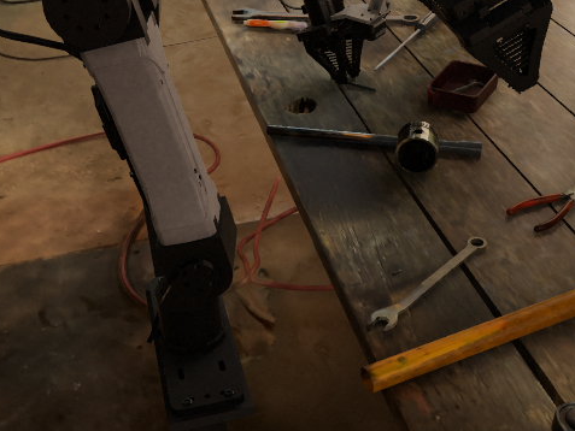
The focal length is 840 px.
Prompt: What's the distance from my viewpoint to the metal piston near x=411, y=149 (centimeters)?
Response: 112.4 centimeters

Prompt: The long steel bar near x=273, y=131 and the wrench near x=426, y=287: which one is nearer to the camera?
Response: the wrench

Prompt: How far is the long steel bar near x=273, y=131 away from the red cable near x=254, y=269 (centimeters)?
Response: 107.8 centimeters

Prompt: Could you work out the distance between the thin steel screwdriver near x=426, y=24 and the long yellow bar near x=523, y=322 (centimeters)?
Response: 77.5 centimeters

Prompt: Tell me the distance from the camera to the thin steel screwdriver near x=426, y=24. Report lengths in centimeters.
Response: 146.4 centimeters

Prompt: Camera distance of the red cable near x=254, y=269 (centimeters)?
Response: 223.2 centimeters

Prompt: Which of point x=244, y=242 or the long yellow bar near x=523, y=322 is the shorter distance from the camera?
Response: the long yellow bar near x=523, y=322

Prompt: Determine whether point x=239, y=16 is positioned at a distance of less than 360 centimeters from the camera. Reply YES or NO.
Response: YES

